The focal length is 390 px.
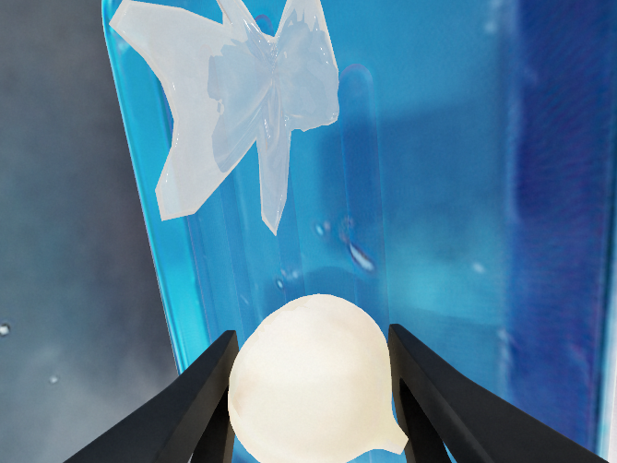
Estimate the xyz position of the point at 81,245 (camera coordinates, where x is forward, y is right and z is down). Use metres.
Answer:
(0.268, -0.158, 0.010)

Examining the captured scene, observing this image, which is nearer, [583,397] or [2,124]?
[583,397]

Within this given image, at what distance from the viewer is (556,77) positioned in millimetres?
78

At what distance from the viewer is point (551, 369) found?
0.299 feet

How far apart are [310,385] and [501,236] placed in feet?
0.200

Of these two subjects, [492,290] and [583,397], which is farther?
[492,290]

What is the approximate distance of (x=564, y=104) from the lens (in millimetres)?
77

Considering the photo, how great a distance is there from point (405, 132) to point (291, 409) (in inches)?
3.16

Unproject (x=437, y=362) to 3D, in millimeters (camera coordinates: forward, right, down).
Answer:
(85, 28, 28)

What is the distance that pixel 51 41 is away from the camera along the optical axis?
0.251 metres

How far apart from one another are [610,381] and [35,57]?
320mm

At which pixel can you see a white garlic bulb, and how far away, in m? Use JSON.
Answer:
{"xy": [308, 358], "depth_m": 0.089}

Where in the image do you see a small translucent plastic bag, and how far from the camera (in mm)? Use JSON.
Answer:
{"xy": [266, 100], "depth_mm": 152}

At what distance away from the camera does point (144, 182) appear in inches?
9.28

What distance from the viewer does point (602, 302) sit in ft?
0.246

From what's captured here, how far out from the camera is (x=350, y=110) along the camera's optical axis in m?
0.126

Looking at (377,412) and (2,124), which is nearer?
(377,412)

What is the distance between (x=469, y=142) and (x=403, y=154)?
0.020m

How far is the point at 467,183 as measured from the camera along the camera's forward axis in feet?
0.343
